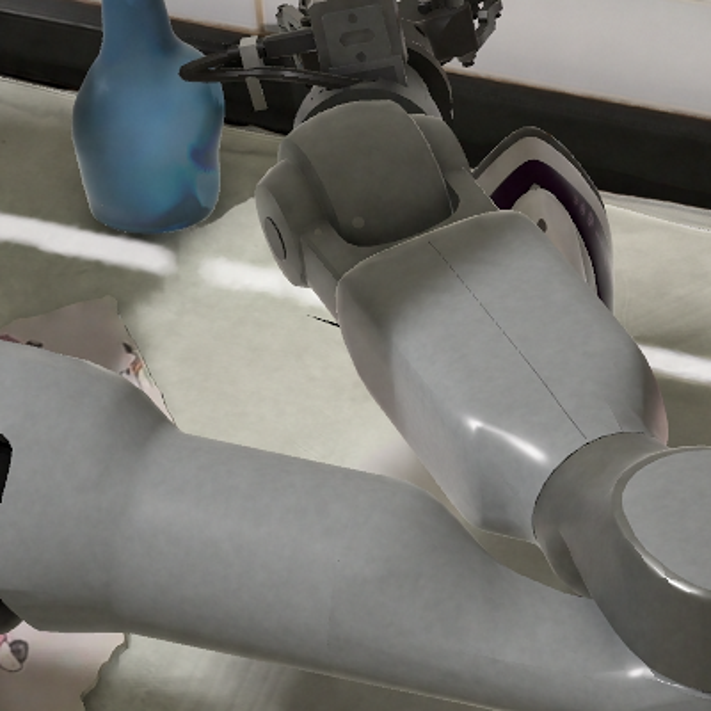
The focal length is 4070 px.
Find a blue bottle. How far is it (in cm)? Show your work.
Position in the image: (155, 125)
Edges: (71, 117), (223, 117)
Apparent size = 223 − 71 = 152 px
Physical size ≈ 9.4 cm
Depth = focal length × physical size / apparent size = 4070 × 9.4 / 152 = 251.7 cm
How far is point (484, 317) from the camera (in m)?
1.81
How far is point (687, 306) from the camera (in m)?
2.50
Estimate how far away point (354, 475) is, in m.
1.71
